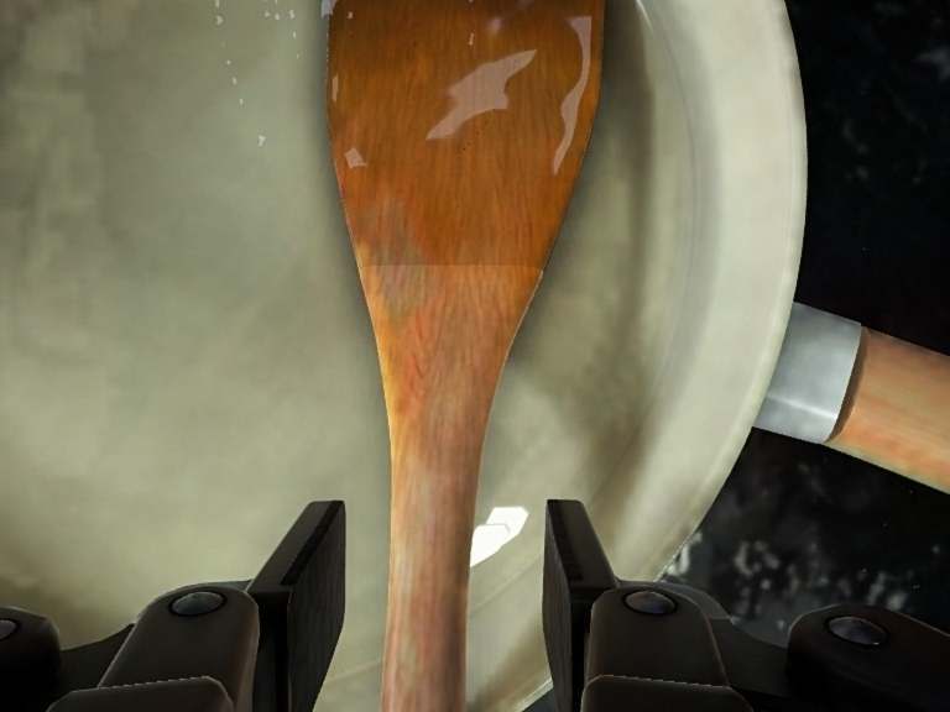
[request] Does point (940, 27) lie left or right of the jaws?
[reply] right
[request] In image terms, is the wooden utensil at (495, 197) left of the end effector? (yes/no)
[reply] No
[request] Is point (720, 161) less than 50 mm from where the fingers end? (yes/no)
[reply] No
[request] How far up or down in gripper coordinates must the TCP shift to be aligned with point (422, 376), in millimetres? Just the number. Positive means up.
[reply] 25
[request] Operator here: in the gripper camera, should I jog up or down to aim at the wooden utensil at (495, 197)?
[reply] up
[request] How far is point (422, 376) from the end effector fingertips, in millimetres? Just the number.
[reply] 50
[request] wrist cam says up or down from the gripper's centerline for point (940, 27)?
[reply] up
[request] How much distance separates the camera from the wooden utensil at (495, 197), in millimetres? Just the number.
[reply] 181
